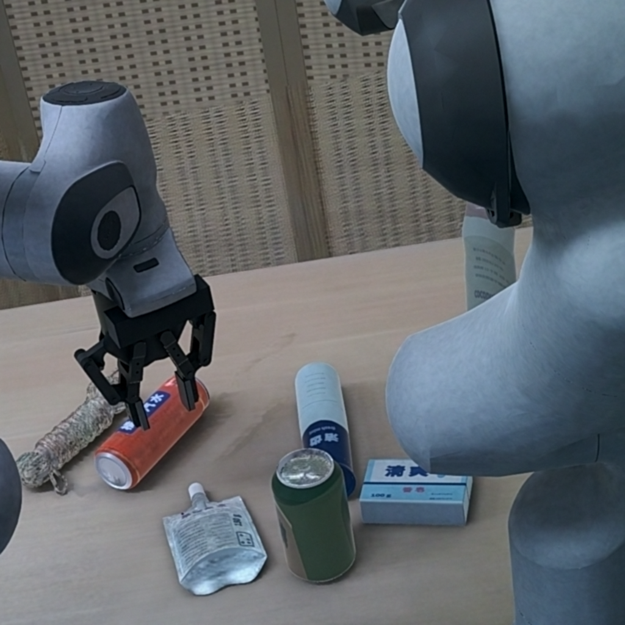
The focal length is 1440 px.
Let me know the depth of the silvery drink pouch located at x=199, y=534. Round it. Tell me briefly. It's 1.4 m away.
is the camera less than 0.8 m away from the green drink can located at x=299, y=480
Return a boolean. false
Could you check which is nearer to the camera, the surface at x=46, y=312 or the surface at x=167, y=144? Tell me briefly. I'd say the surface at x=46, y=312.
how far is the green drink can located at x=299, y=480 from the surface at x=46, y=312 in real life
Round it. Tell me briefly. It's about 0.6 m.
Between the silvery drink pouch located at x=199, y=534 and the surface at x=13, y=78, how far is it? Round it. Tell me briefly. Around 1.3 m, point to point.
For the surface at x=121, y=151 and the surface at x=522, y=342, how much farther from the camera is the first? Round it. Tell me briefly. The surface at x=121, y=151 is 0.4 m farther back.
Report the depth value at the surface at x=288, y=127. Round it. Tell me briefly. It's roughly 2.5 m from the lens.
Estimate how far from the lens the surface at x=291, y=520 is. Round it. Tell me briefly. I'd estimate 1.3 m.
